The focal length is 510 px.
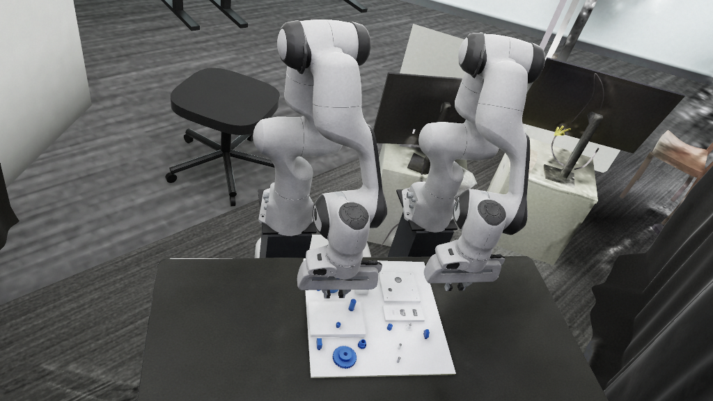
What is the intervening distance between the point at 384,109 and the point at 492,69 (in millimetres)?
1044

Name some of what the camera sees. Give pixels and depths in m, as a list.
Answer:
- stool [212, 107]: 2.510 m

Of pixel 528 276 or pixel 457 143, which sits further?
pixel 528 276

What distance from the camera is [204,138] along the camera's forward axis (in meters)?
2.913

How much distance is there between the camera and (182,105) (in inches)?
97.53

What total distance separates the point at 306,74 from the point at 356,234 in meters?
0.429

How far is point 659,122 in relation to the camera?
237.4 cm

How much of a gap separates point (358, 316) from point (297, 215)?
0.371m

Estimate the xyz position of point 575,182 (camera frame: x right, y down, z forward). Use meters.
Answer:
(1.094, -0.092, 2.566)

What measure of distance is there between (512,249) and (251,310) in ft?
5.997

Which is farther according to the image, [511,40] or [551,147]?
[551,147]

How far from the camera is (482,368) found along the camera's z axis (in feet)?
4.572

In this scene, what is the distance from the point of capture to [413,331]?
1432mm

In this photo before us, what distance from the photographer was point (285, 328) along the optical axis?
4.491ft

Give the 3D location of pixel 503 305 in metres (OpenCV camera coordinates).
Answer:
(0.448, 0.323, 1.572)

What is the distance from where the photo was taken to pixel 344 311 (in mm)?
1421

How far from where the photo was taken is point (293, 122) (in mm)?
1402

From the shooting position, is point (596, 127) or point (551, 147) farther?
point (551, 147)
